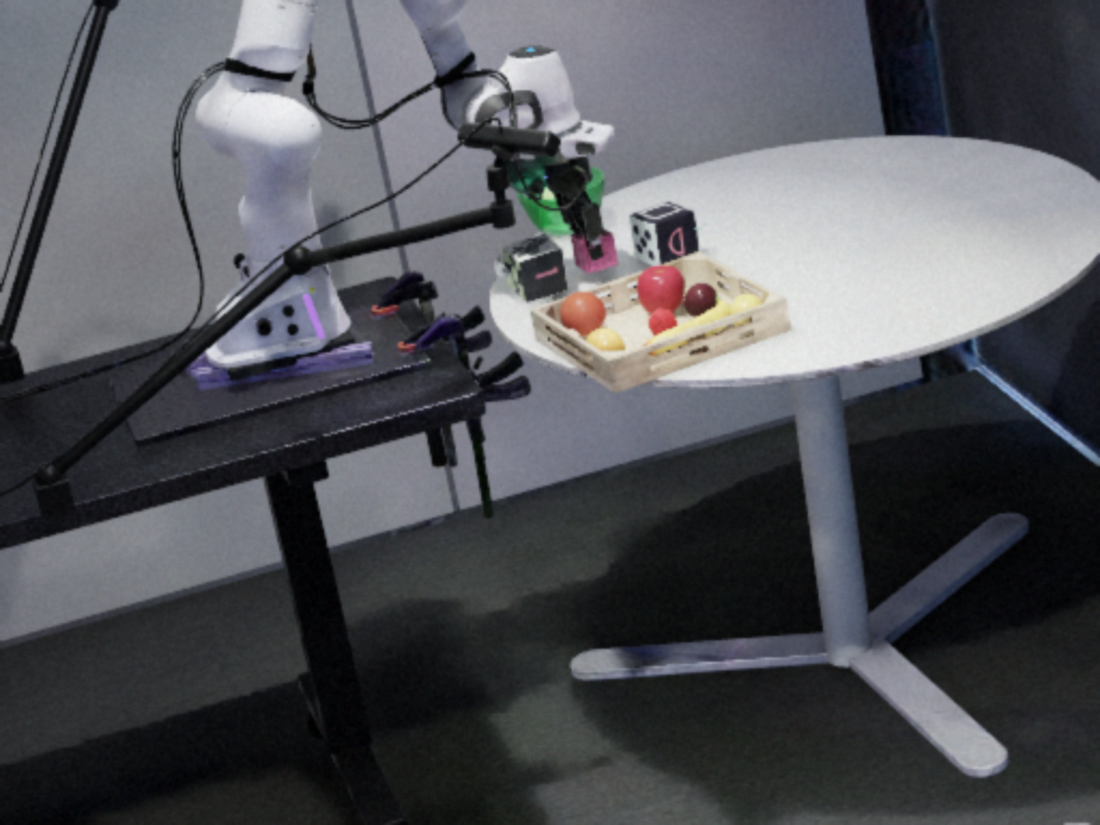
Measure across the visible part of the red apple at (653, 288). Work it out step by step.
Actual size ≈ 7.5 cm
Endpoints: (636, 290), (685, 286)
Size in the image = √((685 - 636)² + (290 - 286)²) = 49 px
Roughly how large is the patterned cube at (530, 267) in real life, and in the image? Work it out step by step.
Actual size ≈ 9.9 cm
Endpoints: (522, 241), (541, 298)
Size in the image = √((541 - 522)² + (298 - 241)²) = 60 px
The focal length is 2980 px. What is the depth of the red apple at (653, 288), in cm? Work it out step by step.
Distance from the camera = focal length × actual size / size in the image = 2980 × 7.5 / 49 = 456.1 cm
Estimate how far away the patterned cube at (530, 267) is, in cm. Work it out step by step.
Distance from the camera = focal length × actual size / size in the image = 2980 × 9.9 / 60 = 491.7 cm
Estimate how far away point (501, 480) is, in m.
5.84
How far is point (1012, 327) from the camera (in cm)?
580.2
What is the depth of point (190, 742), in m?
5.19
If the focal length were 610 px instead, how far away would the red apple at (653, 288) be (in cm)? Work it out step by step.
Distance from the camera = focal length × actual size / size in the image = 610 × 7.5 / 49 = 93.4 cm
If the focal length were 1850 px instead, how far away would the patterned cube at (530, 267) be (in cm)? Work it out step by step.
Distance from the camera = focal length × actual size / size in the image = 1850 × 9.9 / 60 = 305.2 cm
